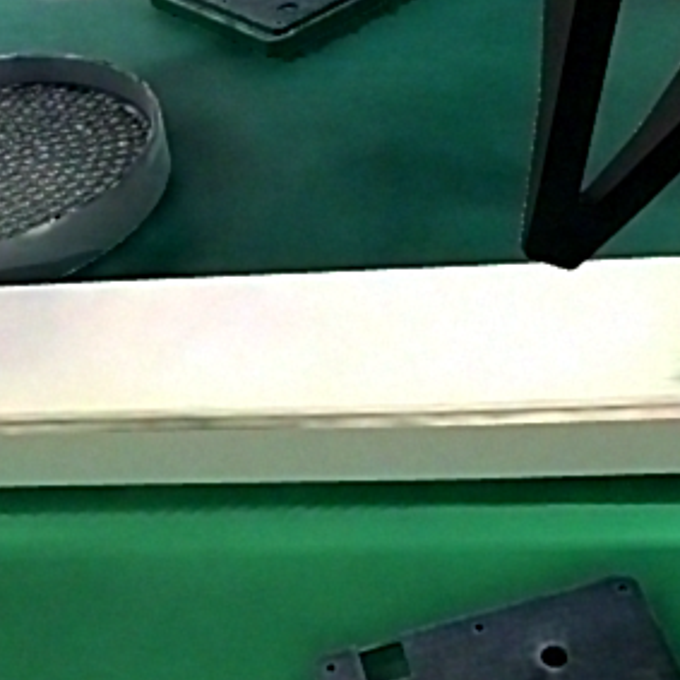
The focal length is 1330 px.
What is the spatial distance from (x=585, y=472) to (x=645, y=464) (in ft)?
0.045

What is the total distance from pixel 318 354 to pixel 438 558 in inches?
2.39

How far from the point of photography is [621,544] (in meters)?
0.291

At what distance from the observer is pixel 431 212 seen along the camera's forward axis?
1.299ft

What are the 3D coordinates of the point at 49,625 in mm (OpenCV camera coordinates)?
(-64, 63, 295)

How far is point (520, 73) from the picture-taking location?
0.453 meters

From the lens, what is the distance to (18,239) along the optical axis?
0.378 metres

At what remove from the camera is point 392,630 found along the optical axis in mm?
281

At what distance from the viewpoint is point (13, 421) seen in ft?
1.051

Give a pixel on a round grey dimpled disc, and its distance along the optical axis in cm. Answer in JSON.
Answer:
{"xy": [80, 140], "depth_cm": 43.4}

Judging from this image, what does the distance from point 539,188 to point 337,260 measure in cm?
12.8

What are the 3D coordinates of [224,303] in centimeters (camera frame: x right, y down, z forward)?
(-3.0, -0.9, 34.6)

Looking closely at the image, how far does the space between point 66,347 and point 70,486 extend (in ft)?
0.119

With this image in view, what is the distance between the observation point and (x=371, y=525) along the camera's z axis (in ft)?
1.002

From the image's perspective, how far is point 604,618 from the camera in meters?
0.271
